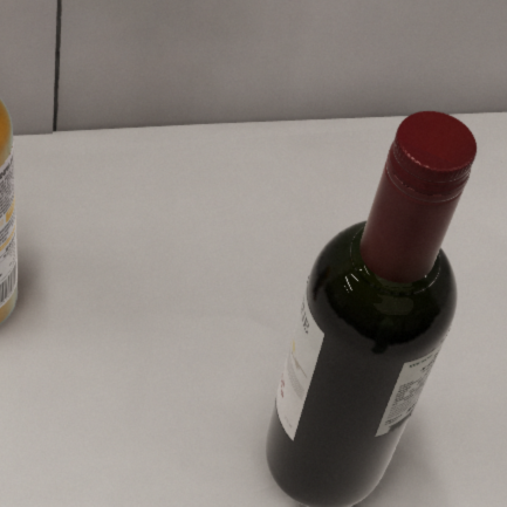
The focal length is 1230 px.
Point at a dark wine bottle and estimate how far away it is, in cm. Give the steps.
Pixel: (361, 313)
Opposite edges: (298, 312), (435, 361)
Apparent size = sqrt((435 - 298)**2 + (361 - 312)**2) = 145 px
True size ~ 5.9 cm
Distance = focal length * true size / apparent size = 1230 * 5.9 / 145 = 50.0 cm
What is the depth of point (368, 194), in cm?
72.3
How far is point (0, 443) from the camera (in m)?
0.584
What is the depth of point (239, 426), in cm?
61.0
